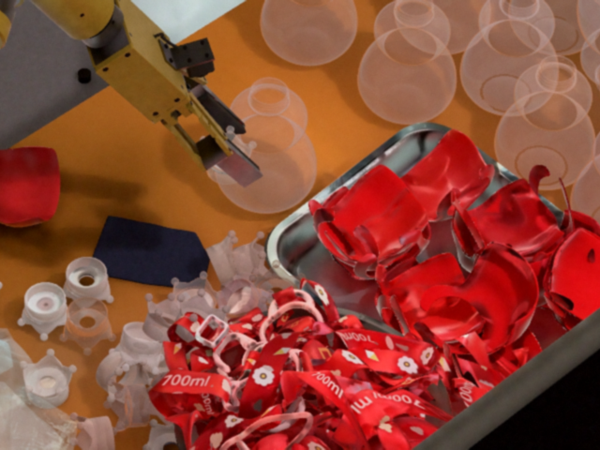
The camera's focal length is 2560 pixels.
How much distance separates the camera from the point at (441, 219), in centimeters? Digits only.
248
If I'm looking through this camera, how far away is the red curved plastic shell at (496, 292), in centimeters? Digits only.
238
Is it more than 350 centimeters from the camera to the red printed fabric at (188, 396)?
No
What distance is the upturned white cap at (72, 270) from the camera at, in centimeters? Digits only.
243
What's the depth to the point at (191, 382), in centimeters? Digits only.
225
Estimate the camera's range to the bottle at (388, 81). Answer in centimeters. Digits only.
254
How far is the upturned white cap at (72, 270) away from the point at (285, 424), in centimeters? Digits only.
32
